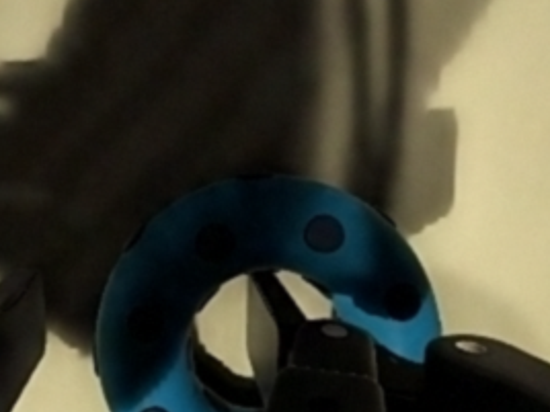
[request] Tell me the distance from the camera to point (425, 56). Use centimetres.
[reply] The camera depth at point (425, 56) is 15.3 centimeters.
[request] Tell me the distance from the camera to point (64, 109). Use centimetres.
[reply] The camera depth at point (64, 109) is 12.9 centimeters.
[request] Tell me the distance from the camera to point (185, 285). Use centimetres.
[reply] The camera depth at point (185, 285) is 11.7 centimeters.
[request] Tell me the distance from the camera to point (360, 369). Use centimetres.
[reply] The camera depth at point (360, 369) is 6.7 centimeters.
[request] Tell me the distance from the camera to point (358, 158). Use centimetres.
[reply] The camera depth at point (358, 158) is 15.2 centimeters.
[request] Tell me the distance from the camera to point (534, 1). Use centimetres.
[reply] The camera depth at point (534, 1) is 15.9 centimeters.
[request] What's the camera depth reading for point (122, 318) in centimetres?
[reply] The range from the camera to point (122, 318) is 11.5 centimeters.
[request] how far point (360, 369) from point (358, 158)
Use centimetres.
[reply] Measured point to point, point (360, 369) and point (358, 158) are 9.3 centimeters apart.
